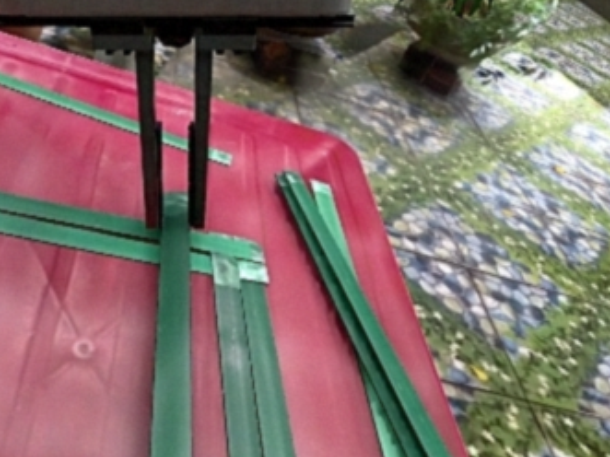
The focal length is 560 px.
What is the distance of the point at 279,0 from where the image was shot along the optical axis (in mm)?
252

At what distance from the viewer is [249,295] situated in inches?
11.89

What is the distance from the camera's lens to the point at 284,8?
254 millimetres

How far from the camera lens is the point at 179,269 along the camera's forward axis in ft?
0.888

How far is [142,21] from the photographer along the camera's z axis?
0.246 m

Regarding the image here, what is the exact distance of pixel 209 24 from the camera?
0.829ft

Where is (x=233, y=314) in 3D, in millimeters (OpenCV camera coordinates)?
(-38, 44, 284)

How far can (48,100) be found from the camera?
360 millimetres

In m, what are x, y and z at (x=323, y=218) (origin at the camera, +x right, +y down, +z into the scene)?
(0.009, -0.006, 0.394)

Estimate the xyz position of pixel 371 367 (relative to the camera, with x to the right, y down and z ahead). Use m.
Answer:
(0.032, 0.072, 0.296)

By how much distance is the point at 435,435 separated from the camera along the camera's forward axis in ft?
0.902

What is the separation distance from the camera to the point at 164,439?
19.6 centimetres
